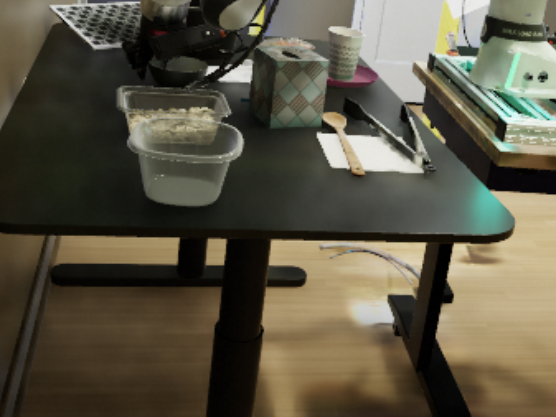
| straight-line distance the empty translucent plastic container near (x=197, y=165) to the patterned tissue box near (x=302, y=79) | 0.45 m |
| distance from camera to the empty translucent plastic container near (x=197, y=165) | 1.10 m |
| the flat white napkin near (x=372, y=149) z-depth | 1.44 m |
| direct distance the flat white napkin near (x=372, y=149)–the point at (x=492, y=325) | 1.05 m |
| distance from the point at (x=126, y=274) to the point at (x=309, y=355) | 0.57 m |
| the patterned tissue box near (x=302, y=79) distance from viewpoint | 1.48 m |
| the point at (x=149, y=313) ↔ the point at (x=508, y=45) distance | 1.18 m |
